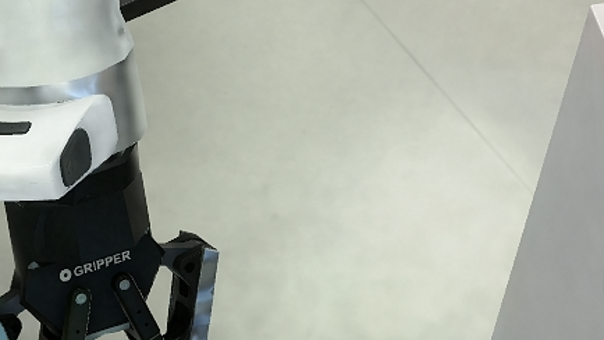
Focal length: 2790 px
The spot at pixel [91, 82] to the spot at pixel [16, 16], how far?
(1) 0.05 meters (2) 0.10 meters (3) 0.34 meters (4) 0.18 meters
(1) 0.05 meters
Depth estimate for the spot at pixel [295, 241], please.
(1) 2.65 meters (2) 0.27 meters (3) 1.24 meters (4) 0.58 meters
(1) 2.65 meters
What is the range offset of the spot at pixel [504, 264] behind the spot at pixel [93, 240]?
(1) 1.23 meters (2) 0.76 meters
(1) 1.23 meters
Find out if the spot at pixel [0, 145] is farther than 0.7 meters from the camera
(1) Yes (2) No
(1) Yes
